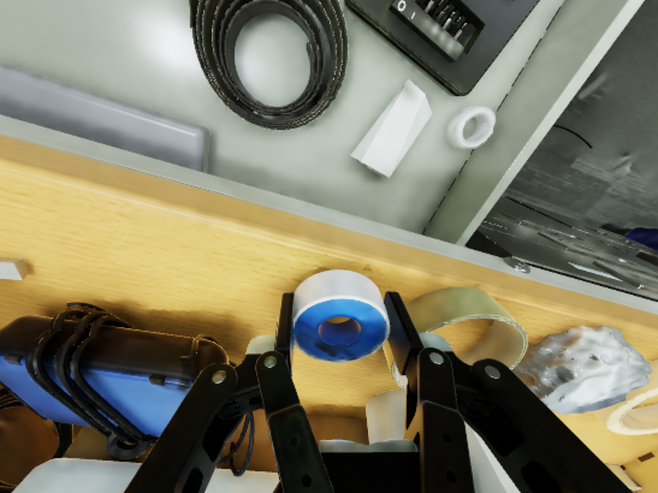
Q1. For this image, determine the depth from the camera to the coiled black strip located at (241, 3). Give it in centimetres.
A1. 18.5

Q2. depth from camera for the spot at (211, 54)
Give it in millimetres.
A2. 200

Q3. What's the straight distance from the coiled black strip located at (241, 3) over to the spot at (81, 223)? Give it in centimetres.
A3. 19.0

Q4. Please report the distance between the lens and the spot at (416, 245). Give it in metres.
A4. 0.193

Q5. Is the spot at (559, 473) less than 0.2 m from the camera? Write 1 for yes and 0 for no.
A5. 1

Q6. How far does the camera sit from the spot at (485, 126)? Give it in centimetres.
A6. 25.2

